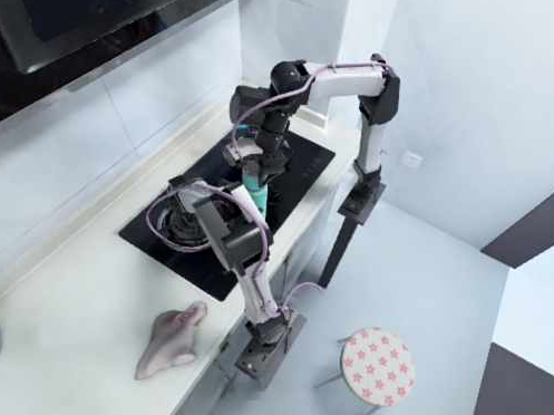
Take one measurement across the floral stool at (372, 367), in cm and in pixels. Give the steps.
Actual span ≈ 28.9 cm
Edge pixels: (354, 395), (394, 334)
Apparent span = √((394 − 354)² + (395 − 334)²) = 73 px
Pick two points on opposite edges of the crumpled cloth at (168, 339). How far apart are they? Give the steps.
Actual span ≈ 11.1 cm
Edge pixels: (151, 333), (190, 348)
Apparent span = √((190 − 151)² + (348 − 333)²) = 42 px
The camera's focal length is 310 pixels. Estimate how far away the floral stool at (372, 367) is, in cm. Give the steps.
Depth = focal length × actual span ÷ apparent span = 310 × 28.9 ÷ 73 = 122.7 cm
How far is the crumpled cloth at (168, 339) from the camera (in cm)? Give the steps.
Depth = focal length × actual span ÷ apparent span = 310 × 11.1 ÷ 42 = 81.9 cm
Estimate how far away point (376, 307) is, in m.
1.763
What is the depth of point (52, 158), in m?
0.802
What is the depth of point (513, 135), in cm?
142.4
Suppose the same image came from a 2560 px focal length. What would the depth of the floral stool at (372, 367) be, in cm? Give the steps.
Depth = focal length × actual span ÷ apparent span = 2560 × 28.9 ÷ 73 = 1013.5 cm
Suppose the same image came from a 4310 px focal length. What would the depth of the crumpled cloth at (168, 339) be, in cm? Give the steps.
Depth = focal length × actual span ÷ apparent span = 4310 × 11.1 ÷ 42 = 1139.1 cm
